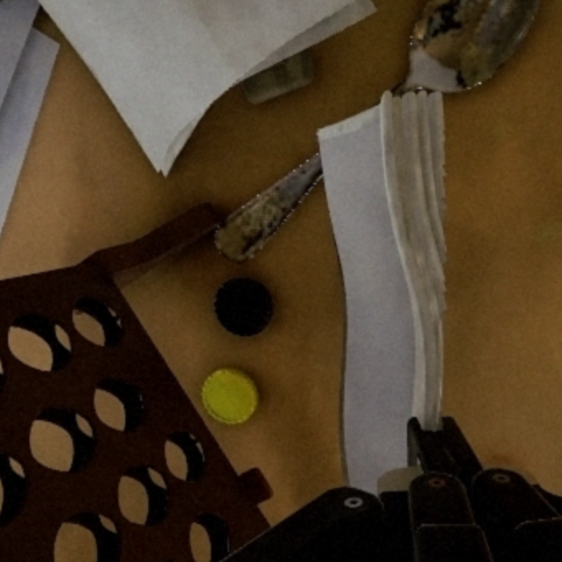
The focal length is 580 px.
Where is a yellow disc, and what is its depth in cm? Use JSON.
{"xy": [228, 404], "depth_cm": 32.9}
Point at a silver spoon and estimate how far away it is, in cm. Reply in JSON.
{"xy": [465, 10], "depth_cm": 25.2}
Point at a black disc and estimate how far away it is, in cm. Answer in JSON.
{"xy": [238, 300], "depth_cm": 31.0}
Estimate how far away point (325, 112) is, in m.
0.279
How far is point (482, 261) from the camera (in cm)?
28.5
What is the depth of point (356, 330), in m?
0.199
